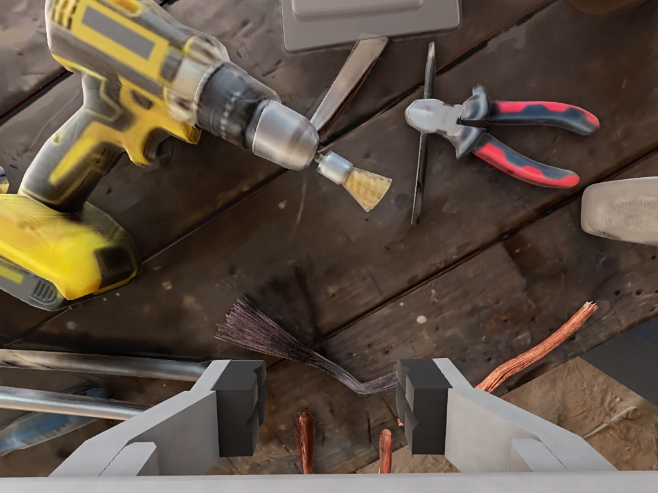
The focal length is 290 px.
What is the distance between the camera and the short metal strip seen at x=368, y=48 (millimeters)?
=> 244 millimeters
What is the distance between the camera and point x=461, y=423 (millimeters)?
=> 67 millimeters
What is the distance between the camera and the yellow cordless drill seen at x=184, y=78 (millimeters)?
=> 195 millimeters
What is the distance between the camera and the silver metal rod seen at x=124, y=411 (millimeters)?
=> 264 millimeters
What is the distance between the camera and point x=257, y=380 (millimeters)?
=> 80 millimeters
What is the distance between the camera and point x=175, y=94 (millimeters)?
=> 198 millimeters
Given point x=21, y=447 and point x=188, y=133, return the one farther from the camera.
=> point x=21, y=447
